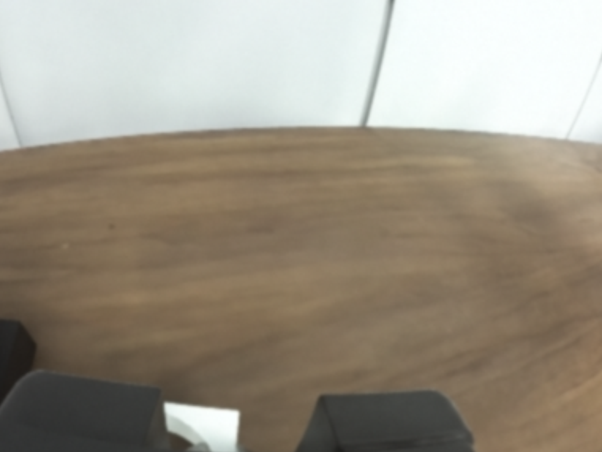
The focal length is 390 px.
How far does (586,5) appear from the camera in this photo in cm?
38.2

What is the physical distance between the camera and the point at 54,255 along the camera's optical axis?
0.776 ft

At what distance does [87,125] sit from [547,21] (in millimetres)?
570

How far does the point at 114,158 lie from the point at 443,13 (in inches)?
14.21

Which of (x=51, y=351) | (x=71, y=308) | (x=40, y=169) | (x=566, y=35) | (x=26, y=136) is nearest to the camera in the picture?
(x=51, y=351)

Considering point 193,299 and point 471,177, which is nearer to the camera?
point 193,299

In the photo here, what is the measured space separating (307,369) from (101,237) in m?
0.17

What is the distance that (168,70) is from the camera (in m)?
0.35

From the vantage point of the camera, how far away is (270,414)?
193mm

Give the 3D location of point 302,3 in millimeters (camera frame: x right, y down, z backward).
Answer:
(10, -205, -327)

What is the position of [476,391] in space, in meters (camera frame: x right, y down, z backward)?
(0.116, 0.102, -0.221)

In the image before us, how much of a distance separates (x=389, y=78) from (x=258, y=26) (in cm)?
15.0

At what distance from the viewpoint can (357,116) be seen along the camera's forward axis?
42.5 cm

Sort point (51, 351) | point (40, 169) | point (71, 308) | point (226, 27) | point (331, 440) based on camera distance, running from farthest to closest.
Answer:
point (226, 27) > point (40, 169) > point (71, 308) > point (51, 351) > point (331, 440)

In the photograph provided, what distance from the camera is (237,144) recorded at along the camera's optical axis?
364 mm

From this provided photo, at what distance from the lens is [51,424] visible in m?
0.03

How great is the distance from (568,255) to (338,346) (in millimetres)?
271

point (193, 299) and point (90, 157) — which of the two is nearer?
point (193, 299)

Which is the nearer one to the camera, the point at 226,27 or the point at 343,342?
the point at 343,342

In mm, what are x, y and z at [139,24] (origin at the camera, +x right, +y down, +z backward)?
(-141, -190, -311)

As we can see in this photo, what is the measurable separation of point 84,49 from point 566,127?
681 millimetres

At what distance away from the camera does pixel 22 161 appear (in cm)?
30.2

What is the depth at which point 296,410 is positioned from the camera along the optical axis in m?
0.20
